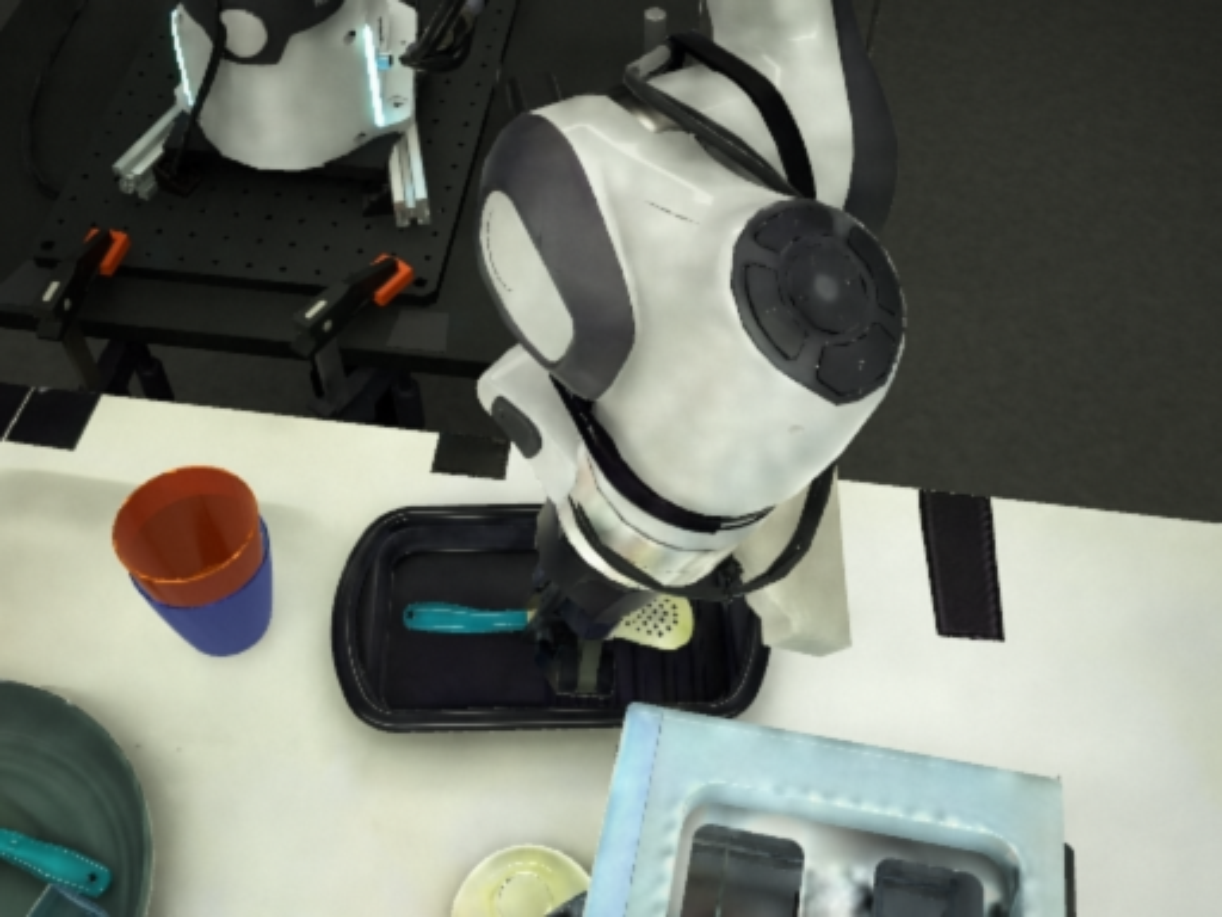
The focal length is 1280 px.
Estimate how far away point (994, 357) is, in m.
1.98
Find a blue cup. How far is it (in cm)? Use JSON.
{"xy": [235, 617], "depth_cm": 71.9}
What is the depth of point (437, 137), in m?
1.02
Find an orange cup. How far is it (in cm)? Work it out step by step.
Location: (158, 528)
Edges: (112, 536), (261, 536)
Span in the image = 261 - 112 = 149 px
True span ≈ 8.0 cm
Depth = focal length × true span / span in the image = 1280 × 8.0 / 149 = 68.7 cm
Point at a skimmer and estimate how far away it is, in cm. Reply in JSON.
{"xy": [421, 619], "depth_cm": 71.1}
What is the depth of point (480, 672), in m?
0.76
